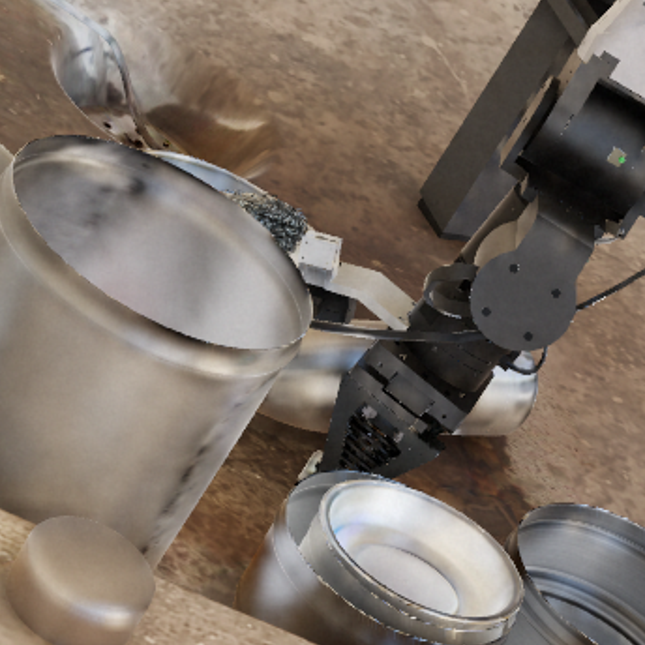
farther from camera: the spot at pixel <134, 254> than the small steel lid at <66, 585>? Yes
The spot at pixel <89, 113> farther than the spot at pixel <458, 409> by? The spot at pixel <89, 113> is farther by 0.46 m.
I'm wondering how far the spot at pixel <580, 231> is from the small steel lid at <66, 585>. About 0.38 m.
